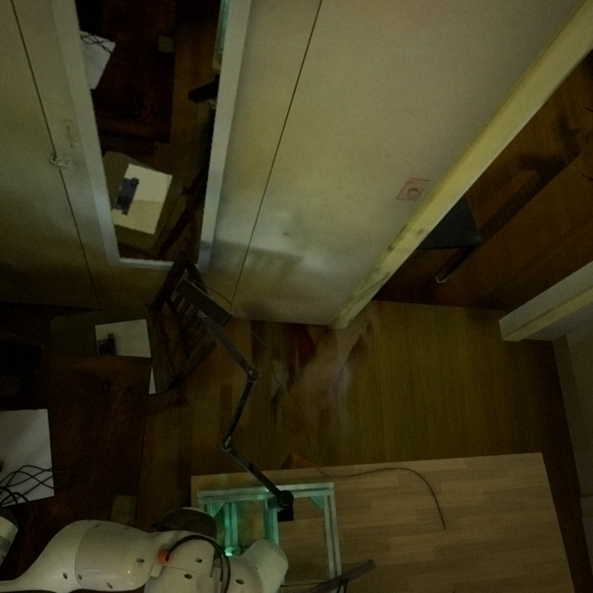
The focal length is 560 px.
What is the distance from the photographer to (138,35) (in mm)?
1163

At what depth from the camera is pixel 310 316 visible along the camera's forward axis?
275.7 cm

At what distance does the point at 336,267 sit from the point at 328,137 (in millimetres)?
808

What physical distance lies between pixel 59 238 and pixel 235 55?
1139 millimetres

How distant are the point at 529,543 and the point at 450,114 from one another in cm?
140.1

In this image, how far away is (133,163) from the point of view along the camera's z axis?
5.153 feet

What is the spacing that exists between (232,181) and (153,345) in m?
0.804

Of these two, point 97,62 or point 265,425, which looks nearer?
point 97,62

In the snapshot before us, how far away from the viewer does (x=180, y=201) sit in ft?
5.781

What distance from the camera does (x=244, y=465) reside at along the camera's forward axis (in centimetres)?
153.5

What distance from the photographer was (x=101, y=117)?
1394 mm

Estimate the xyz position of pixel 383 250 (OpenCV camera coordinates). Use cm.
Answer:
(32.8, -17.4, 211.6)

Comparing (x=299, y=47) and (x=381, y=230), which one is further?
(x=381, y=230)

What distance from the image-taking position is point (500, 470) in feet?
6.324

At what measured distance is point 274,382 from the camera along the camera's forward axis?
8.871 feet

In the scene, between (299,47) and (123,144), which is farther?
(123,144)

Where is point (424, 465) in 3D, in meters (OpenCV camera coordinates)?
(0.428, 0.566, 1.877)
